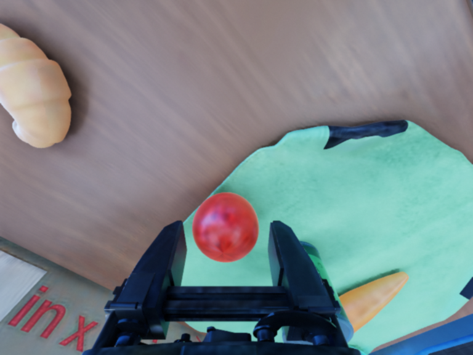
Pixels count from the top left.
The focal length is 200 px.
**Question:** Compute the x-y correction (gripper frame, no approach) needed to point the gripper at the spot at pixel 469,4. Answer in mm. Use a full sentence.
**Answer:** It's 124 millimetres to the right and 121 millimetres up in the gripper's frame.

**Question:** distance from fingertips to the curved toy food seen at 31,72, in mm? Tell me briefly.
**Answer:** It measures 130 millimetres.

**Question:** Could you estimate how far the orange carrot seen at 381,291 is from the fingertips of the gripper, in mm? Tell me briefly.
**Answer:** 162 millimetres from the fingertips.

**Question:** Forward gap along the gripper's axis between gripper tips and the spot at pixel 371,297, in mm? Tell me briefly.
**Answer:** Approx. 15 millimetres.

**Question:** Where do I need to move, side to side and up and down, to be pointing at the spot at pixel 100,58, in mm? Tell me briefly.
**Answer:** Shift it 70 millimetres to the left and 97 millimetres up.

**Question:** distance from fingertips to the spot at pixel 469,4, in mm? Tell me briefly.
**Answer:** Around 176 millimetres, I'd say.

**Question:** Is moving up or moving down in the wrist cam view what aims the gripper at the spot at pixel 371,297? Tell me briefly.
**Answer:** Go down to aim at the spot at pixel 371,297.

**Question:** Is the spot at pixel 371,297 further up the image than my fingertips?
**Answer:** No.

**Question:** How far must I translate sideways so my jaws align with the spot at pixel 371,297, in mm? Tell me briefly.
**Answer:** 128 millimetres to the right, roughly.

